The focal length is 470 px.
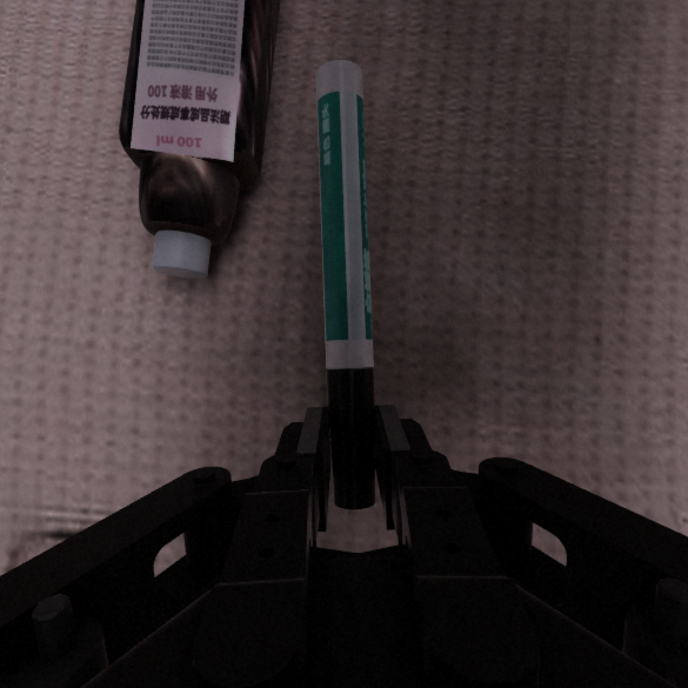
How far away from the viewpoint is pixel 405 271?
0.224 m

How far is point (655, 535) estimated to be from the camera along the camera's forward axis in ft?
0.265

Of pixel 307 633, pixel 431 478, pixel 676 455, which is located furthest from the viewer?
pixel 676 455

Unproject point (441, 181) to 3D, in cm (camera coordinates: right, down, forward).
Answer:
(4.8, -7.9, 22.6)

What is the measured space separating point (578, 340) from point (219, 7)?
21.5 centimetres

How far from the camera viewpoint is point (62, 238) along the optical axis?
225 millimetres

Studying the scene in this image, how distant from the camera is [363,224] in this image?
15.2 centimetres

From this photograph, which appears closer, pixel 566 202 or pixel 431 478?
pixel 431 478

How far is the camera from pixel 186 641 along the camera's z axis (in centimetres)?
6.4

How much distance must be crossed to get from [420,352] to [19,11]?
0.267 metres

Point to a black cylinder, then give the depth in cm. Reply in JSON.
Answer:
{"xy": [344, 416], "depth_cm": 14.7}

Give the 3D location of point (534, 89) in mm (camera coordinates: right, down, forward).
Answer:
(94, -125, 228)

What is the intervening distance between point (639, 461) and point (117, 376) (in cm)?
24.8

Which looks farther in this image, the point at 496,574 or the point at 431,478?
the point at 431,478

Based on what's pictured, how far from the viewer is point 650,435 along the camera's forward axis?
0.220 m

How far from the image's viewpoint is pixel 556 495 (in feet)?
0.308

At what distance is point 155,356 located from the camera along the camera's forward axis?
8.74 inches

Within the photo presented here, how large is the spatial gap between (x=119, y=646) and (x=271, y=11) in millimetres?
238

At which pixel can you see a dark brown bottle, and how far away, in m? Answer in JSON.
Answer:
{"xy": [204, 15], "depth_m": 0.187}
